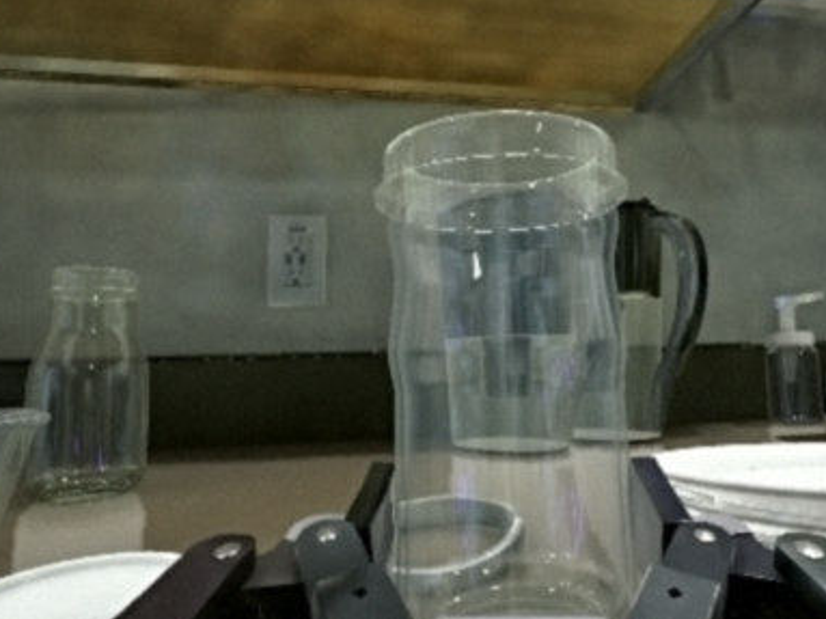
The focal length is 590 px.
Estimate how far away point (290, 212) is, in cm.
74.9
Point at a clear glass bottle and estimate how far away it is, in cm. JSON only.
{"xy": [102, 369], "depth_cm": 42.1}
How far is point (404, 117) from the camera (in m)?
0.790
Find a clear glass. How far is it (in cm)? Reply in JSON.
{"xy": [484, 309], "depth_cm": 13.5}
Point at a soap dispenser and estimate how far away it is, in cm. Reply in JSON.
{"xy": [786, 359], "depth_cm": 75.1}
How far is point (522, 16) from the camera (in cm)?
63.0
